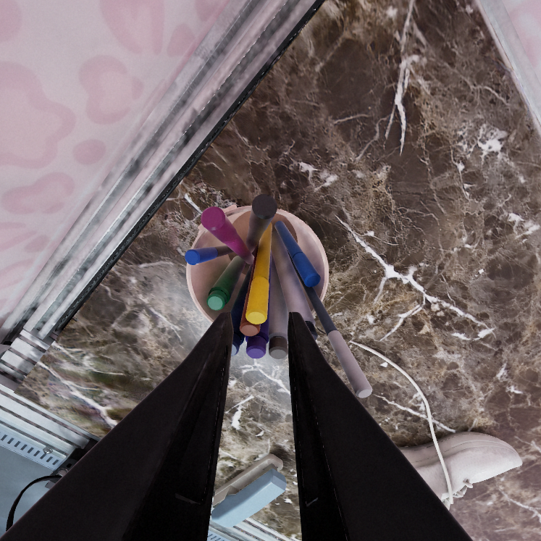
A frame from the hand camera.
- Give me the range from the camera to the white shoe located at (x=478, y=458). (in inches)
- 12.5 inches.
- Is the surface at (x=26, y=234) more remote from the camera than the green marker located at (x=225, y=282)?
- Yep.
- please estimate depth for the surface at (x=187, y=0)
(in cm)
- 17.9 centimeters.
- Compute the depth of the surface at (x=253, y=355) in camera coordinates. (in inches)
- 4.8 inches.
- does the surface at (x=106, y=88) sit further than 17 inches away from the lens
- Nope.
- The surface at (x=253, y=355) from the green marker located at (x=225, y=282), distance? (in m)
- 0.060 meters.
